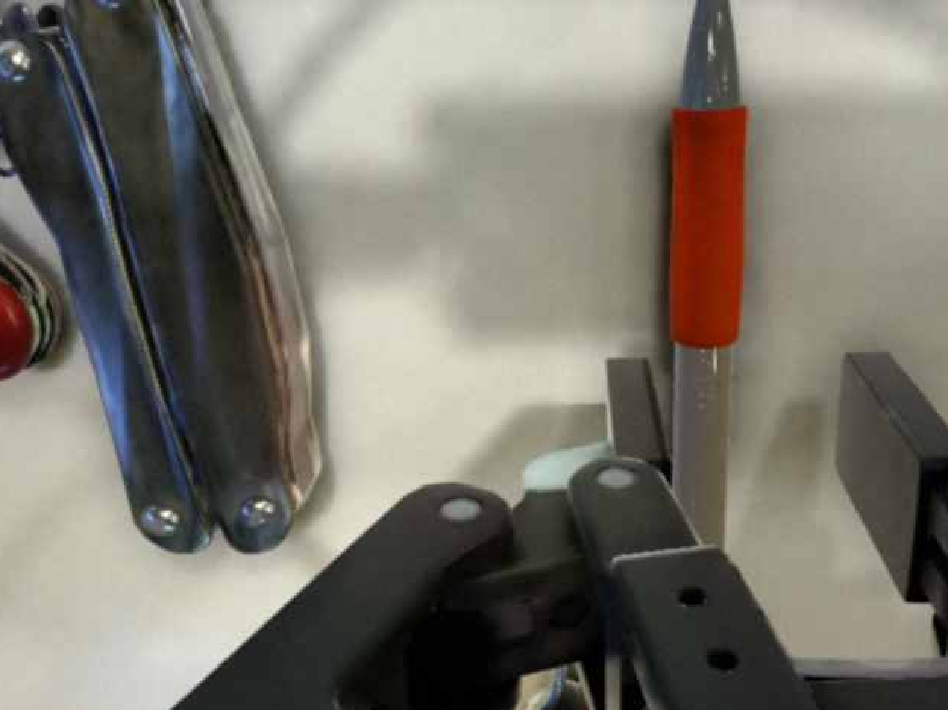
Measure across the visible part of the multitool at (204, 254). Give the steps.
Physical size ≈ 3.5 cm
Edge pixels: (72, 300), (282, 227)
Apparent size = √((282 − 72)² + (300 − 227)²) = 222 px
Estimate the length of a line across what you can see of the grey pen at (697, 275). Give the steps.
Physical size ≈ 1.2 cm
Edge pixels: (670, 275), (743, 276)
Apparent size = √((743 − 670)² + (276 − 275)²) = 73 px
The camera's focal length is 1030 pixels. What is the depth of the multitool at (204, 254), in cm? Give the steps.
Distance from the camera = focal length × physical size ÷ apparent size = 1030 × 3.5 ÷ 222 = 16.2 cm
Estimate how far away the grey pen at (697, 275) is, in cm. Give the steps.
Distance from the camera = focal length × physical size ÷ apparent size = 1030 × 1.2 ÷ 73 = 16.9 cm
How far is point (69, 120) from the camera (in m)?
0.155
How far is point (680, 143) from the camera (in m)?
0.160
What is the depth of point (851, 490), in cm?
15.9
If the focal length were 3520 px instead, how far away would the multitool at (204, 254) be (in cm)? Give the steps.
Distance from the camera = focal length × physical size ÷ apparent size = 3520 × 3.5 ÷ 222 = 55.5 cm
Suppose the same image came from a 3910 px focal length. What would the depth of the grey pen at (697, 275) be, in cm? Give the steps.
Distance from the camera = focal length × physical size ÷ apparent size = 3910 × 1.2 ÷ 73 = 64.3 cm
